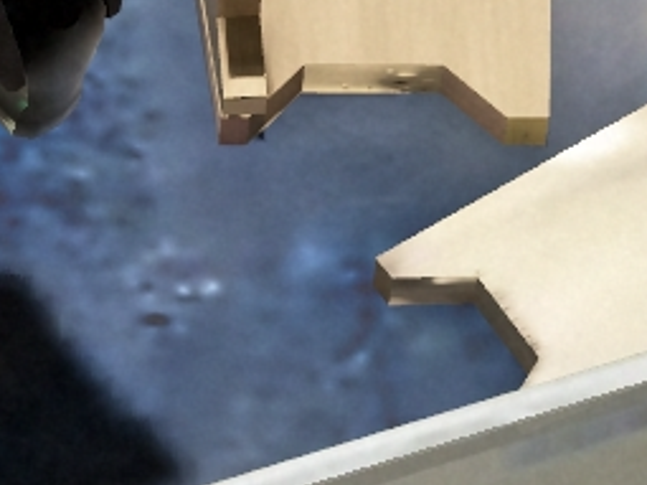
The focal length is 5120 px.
* **measured depth of point (x=348, y=316):** 113.5 cm
* **depth reading for point (x=605, y=351):** 112.0 cm
* **Euclidean point (x=247, y=402)–point (x=531, y=92):** 10.6 cm
* **camera range to point (x=181, y=481):** 110.4 cm
* **point (x=531, y=92) depth from viewpoint:** 116.6 cm
* **depth to point (x=488, y=166):** 116.5 cm
